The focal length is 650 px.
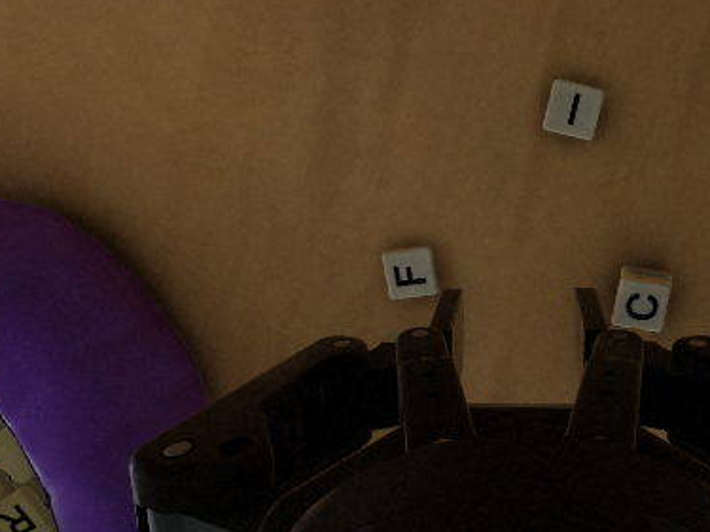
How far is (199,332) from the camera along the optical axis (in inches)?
11.09

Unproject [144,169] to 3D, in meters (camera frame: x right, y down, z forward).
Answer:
(-0.072, -0.038, 0.268)

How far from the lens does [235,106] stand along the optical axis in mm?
252

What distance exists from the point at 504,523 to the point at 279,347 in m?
0.218

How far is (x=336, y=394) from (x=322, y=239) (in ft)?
0.346

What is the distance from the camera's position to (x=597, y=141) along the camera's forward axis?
221mm

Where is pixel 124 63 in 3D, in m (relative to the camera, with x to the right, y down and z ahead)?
(-0.077, -0.075, 0.258)

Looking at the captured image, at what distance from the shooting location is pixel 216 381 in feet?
0.938

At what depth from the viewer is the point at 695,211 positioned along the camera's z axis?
21.8 cm

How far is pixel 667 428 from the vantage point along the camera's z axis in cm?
14.7

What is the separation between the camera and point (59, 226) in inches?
10.55

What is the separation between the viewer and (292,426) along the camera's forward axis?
0.148 m

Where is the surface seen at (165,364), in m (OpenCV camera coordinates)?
(-0.063, 0.034, 0.269)

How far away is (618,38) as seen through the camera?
0.209 metres
